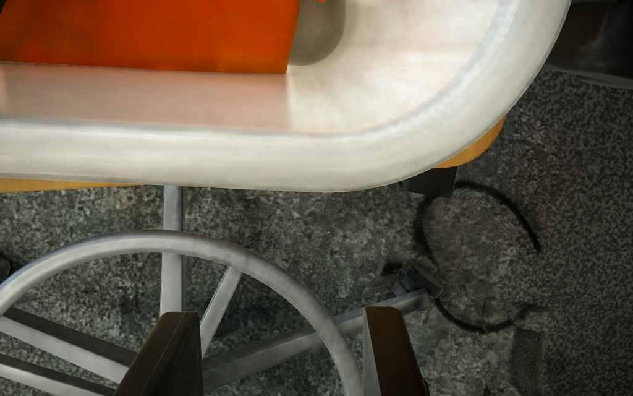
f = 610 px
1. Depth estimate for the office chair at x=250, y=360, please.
The depth is 0.838 m.
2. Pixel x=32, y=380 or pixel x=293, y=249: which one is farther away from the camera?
Looks like pixel x=293, y=249.
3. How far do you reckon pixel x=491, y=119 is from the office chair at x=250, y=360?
About 0.807 m, straight-line.
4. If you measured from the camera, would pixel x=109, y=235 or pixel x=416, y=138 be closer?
Pixel x=416, y=138 is nearer.
